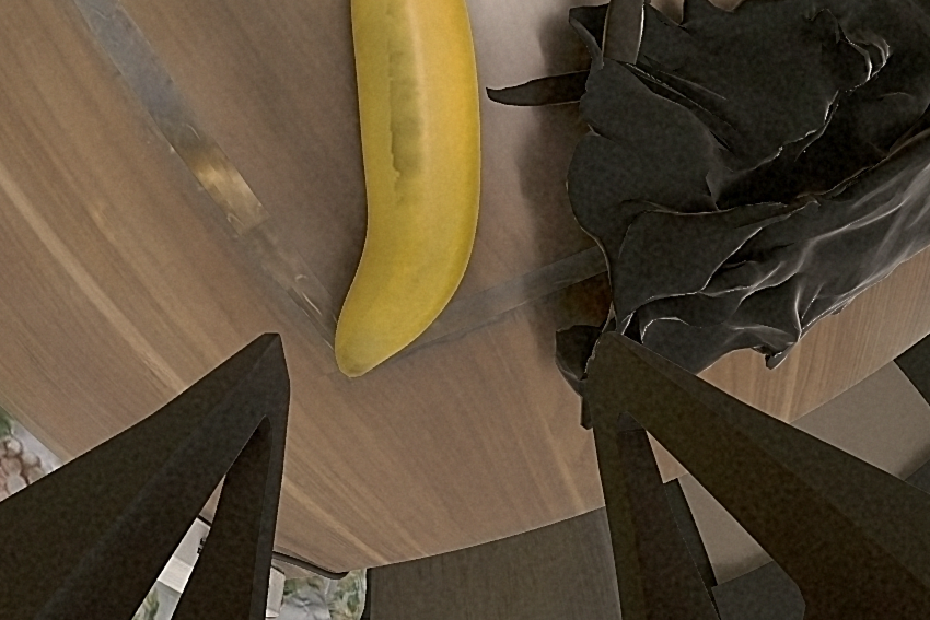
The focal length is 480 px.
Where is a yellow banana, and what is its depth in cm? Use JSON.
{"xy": [413, 117], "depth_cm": 13.1}
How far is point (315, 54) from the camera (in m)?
0.149
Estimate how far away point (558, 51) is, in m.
0.147
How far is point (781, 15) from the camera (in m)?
0.105
